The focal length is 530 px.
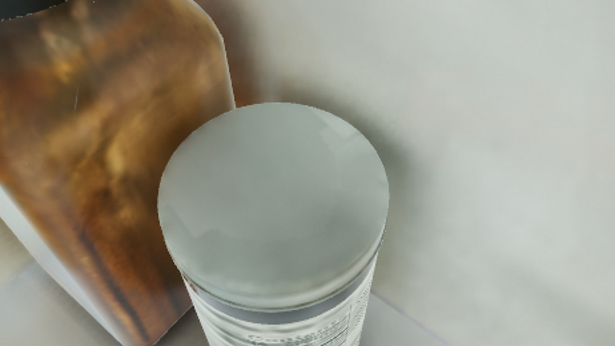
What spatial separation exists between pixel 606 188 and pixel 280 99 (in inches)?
3.94

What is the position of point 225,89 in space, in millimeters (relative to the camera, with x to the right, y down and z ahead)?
(-26, -27, 165)

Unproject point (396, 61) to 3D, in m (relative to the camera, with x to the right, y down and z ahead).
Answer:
(0.022, -0.029, 0.134)

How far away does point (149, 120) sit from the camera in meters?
0.144

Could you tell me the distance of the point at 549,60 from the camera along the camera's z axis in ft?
0.351

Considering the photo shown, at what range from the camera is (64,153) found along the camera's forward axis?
126 mm

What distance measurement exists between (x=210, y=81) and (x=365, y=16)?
5.2 cm

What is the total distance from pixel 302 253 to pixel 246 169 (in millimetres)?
29

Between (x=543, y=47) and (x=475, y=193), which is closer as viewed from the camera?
(x=543, y=47)

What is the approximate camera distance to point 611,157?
113 millimetres

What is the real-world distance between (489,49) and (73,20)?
3.70 inches

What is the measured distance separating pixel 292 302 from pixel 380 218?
29 millimetres

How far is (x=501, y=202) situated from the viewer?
14.4cm

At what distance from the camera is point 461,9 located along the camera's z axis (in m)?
0.112

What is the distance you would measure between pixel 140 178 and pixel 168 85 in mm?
30

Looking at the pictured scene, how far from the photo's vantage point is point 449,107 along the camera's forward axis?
0.435 ft

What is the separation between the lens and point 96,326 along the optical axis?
0.226 meters

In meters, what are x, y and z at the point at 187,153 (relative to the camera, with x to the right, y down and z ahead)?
(-0.033, -0.006, 0.143)

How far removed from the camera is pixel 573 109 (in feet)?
0.365
